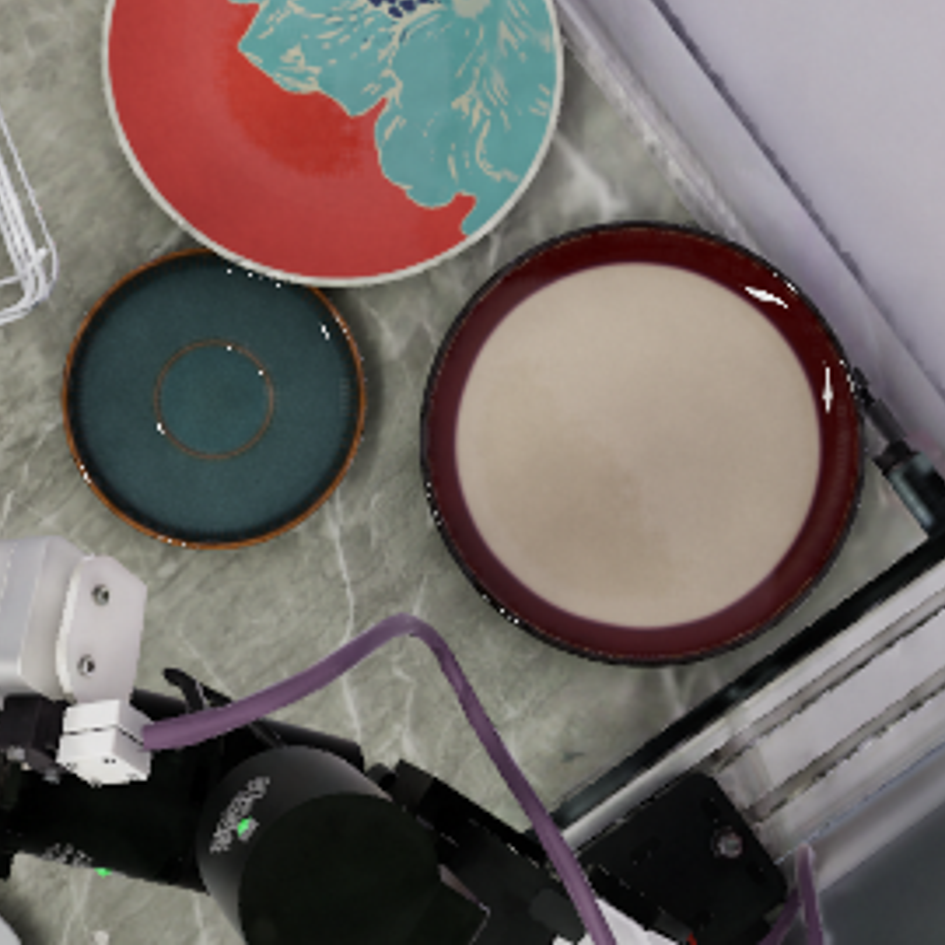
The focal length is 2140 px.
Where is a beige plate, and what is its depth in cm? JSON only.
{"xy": [635, 474], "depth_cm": 100.1}
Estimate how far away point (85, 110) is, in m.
1.022
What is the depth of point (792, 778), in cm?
100.1
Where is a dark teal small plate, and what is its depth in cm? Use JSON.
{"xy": [236, 365], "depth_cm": 100.5}
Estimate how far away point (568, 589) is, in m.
0.995
